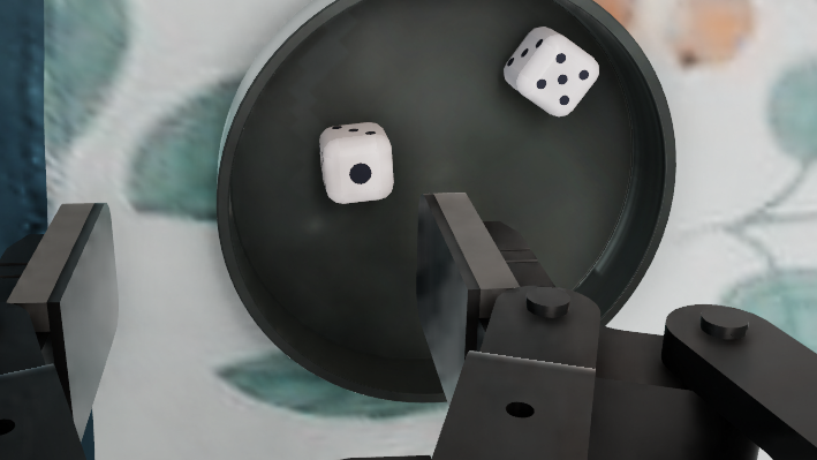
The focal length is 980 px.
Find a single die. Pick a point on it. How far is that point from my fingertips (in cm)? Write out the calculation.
Where the fingertips would meet: at (266, 263), depth ≈ 15.6 cm
Single die: at (364, 178), depth ≈ 17.2 cm
Forward = object depth - fingertip depth = 17.2 - 15.6 = 1.6 cm
Right of the fingertips ≈ 1.7 cm
Down from the fingertips ≈ -1.4 cm
Straight-line distance = √(forward² + right² + down²) = √(1.6² + 1.7² + (-1.4)²) = 2.7 cm
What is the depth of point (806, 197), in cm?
20.1
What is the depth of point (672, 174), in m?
0.18
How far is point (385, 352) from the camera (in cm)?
19.9
